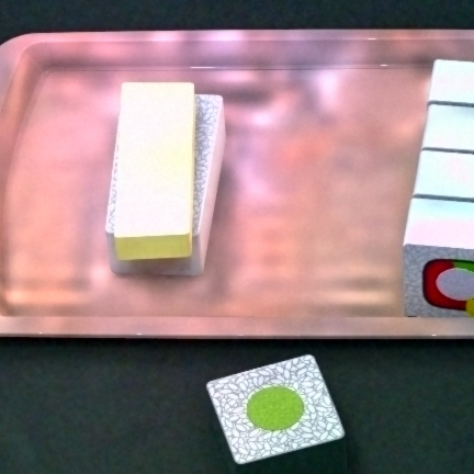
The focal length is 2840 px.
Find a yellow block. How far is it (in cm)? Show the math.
Pixel: (162, 214)
Edges: (117, 170), (194, 172)
Apparent size = sqrt((194 - 117)^2 + (172 - 170)^2) = 77 px
Actual size ≈ 2.6 cm
Distance = focal length * actual size / apparent size = 2840 * 2.6 / 77 = 95.9 cm
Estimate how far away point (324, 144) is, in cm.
102.4
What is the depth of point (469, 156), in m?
0.962
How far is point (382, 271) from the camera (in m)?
0.980
